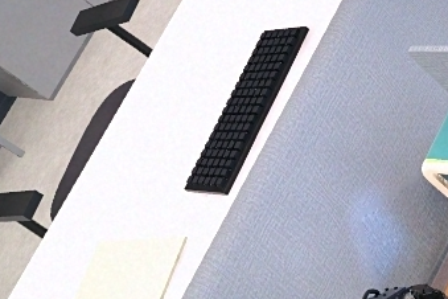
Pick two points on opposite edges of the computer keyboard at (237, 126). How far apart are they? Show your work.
Actual size ≈ 35.7 cm
Opposite edges: (204, 193), (287, 28)
Apparent size = √((287 - 204)² + (193 - 28)²) = 185 px
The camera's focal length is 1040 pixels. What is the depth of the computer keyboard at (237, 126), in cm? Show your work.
Depth = focal length × actual size / apparent size = 1040 × 35.7 / 185 = 200.7 cm
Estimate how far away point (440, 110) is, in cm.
156.6
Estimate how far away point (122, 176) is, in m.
2.160
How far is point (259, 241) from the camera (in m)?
1.535
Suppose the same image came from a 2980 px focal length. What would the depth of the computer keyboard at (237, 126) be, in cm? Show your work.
Depth = focal length × actual size / apparent size = 2980 × 35.7 / 185 = 575.1 cm
